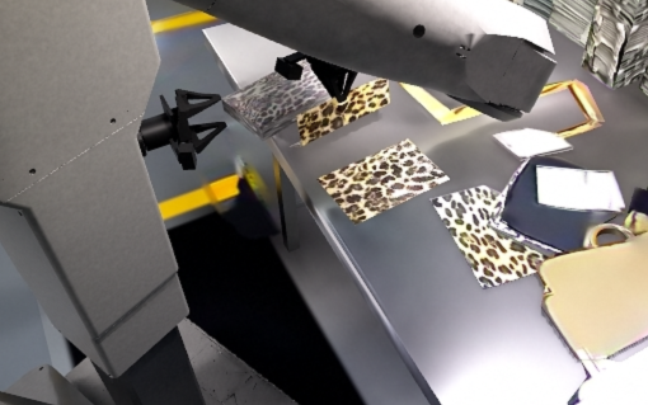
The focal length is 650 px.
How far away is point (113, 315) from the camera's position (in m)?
0.917

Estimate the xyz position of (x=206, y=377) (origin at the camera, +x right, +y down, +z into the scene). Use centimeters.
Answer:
(-25.0, 37.4, 141.0)

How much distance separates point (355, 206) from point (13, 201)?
53.6cm

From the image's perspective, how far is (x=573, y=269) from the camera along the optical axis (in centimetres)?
95.7

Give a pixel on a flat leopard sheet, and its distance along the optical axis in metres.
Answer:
(511, 257), 0.994 metres

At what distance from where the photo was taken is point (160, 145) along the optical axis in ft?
3.875

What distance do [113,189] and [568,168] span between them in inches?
29.56

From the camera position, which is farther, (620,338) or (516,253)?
(516,253)

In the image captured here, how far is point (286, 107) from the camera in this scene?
1224 millimetres

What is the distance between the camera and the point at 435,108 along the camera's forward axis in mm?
1251

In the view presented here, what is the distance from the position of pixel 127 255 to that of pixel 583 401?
62.7 centimetres

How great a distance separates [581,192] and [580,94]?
0.286 meters

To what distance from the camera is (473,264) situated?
987 mm

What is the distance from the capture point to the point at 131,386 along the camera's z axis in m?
1.090

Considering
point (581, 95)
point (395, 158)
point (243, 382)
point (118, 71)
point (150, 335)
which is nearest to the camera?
point (118, 71)

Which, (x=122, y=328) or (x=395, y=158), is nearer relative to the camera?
(x=122, y=328)

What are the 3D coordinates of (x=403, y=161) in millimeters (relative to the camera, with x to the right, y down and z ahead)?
(141, -72, 1149)

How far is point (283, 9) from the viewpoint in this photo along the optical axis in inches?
18.47
